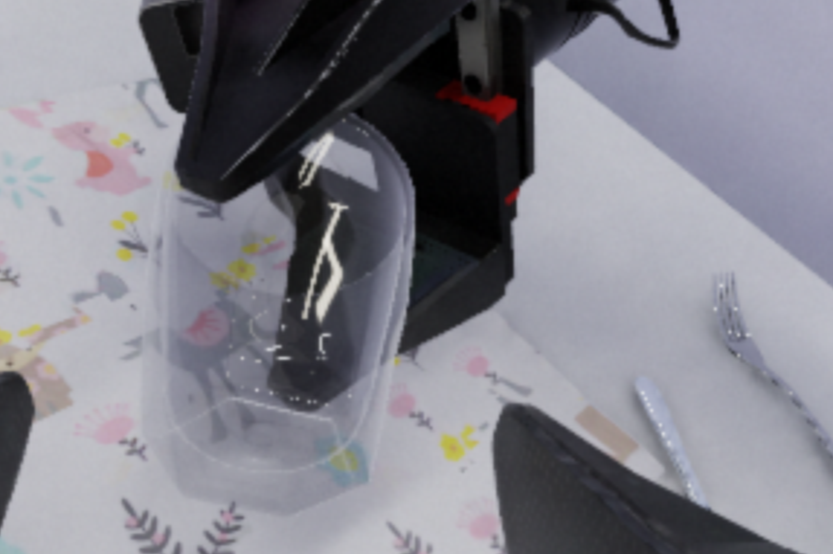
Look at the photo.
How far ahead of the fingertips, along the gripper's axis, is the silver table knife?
146 mm or so.
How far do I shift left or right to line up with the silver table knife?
178 mm right to line up with the silver table knife.
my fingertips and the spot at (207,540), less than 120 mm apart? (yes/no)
No
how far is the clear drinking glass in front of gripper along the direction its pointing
The clear drinking glass is 11 mm ahead.
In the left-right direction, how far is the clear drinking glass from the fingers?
Looks like 6 mm right.
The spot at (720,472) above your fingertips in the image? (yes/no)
No.
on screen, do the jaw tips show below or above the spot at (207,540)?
In the 2D image, the jaw tips are above the spot at (207,540).
